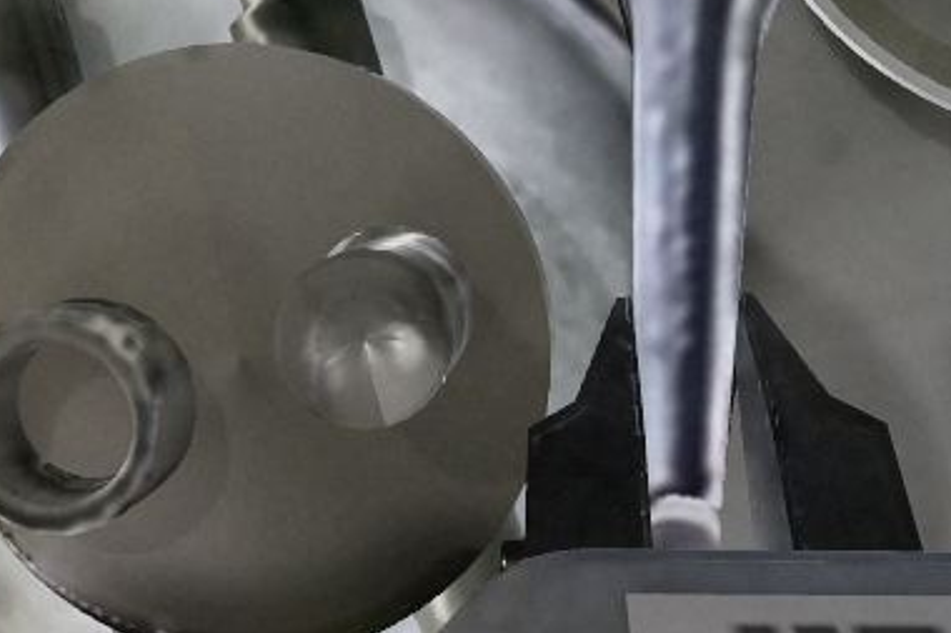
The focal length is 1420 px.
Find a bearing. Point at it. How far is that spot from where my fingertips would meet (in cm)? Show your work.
Where the fingertips would meet: at (681, 304), depth ~ 18.0 cm
Bearing: at (16, 476), depth ~ 21.5 cm
Forward = object depth - fingertip depth = 21.5 - 18.0 = 3.5 cm
Right of the fingertips ~ -9.8 cm
Down from the fingertips ~ 2.8 cm
Straight-line distance = sqrt(forward**2 + right**2 + down**2) = sqrt(3.5**2 + (-9.8)**2 + 2.8**2) = 10.8 cm
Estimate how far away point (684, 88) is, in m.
0.17
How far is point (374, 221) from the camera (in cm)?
22.0
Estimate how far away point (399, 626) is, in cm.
26.3
